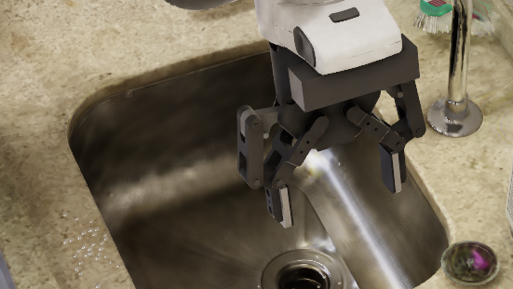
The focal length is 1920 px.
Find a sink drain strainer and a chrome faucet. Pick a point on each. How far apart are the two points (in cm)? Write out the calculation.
Sink drain strainer: pixel (458, 264), depth ≈ 185.6 cm
Chrome faucet: pixel (457, 121), depth ≈ 197.5 cm
Gap across the image ≈ 14.2 cm
Depth gap = 197.5 - 185.6 = 11.9 cm
Straight-line distance = √(gap across the image² + depth gap²) = √(14.2² + 11.9²) = 18.5 cm
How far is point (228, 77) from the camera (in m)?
2.089
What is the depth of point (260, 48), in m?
2.078
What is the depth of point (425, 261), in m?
1.980
